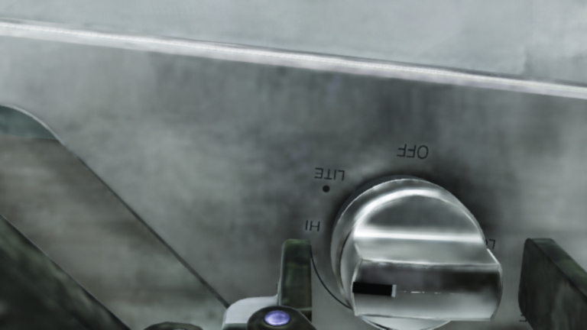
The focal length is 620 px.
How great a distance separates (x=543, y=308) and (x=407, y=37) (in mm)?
84

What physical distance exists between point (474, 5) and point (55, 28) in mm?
120

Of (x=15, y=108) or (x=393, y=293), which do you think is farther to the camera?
(x=15, y=108)

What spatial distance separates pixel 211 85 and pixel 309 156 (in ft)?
0.116

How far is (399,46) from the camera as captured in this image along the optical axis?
18.3 centimetres

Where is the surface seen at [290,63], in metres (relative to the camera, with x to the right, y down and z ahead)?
(-0.001, -0.029, 0.176)

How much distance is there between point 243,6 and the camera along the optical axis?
0.178 m

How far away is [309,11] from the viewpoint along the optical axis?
0.587ft

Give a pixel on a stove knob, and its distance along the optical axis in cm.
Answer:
(413,274), 15.0 cm

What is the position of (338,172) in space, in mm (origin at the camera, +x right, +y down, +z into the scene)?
(14, 2, 184)

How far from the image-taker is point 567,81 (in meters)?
0.185

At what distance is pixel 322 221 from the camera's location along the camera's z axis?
0.187 m

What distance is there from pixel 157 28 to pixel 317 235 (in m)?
0.078

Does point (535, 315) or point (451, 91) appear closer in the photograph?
point (535, 315)

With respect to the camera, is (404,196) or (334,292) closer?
(404,196)

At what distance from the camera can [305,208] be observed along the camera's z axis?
0.611ft

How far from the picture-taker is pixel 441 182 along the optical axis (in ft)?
0.610

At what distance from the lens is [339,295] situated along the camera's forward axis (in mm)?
193
